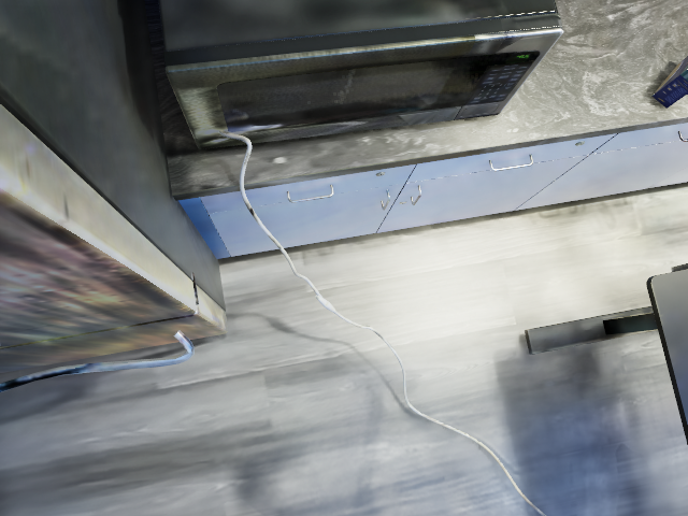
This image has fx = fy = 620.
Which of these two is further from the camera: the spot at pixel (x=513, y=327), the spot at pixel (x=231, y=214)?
spot at pixel (x=513, y=327)
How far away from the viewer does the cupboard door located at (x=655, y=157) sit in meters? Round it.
1.7
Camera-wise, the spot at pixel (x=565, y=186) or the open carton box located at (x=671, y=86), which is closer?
open carton box located at (x=671, y=86)
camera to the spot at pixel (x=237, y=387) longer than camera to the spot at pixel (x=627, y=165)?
yes
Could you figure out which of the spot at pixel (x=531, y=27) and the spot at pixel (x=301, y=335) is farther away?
spot at pixel (x=301, y=335)
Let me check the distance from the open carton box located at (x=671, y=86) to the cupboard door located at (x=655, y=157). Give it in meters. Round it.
0.5
